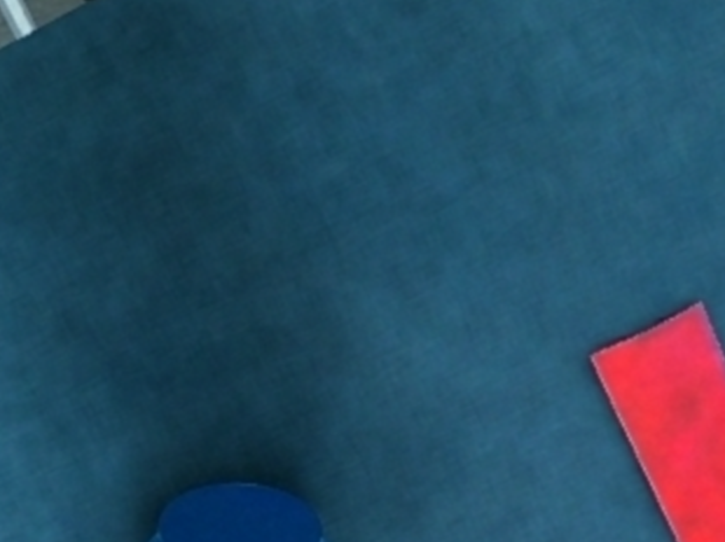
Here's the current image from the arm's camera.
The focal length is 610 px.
- direct distance point x=691, y=384–point x=482, y=106 (cm): 13.4
- the red paper strip at x=698, y=424 z distance from camera (cm): 27.2
- real distance the red paper strip at x=698, y=424 to point x=709, y=421 (cm): 0.5
- which farther point x=43, y=143 vs point x=691, y=384: point x=691, y=384
- straight-line distance point x=286, y=449 to point x=525, y=293 (cm): 10.8
- point x=286, y=449 z-depth (cm): 23.8
- point x=487, y=66 z-depth (cm): 23.6
